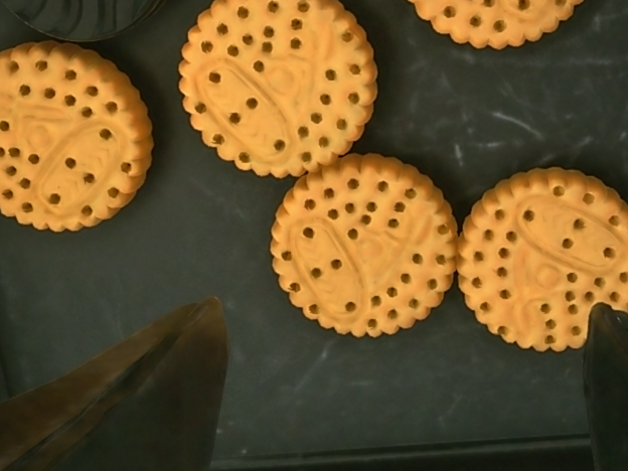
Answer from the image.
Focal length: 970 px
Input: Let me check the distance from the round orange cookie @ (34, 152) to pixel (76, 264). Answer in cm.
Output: 3.7 centimetres
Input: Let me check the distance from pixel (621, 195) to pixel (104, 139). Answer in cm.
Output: 13.2 centimetres
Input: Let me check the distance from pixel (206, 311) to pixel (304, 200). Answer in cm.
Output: 11.8 centimetres
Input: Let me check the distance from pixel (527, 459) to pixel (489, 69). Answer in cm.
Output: 11.0 centimetres
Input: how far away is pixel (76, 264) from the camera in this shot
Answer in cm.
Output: 27.3 centimetres
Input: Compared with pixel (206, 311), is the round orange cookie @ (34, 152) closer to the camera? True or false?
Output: false
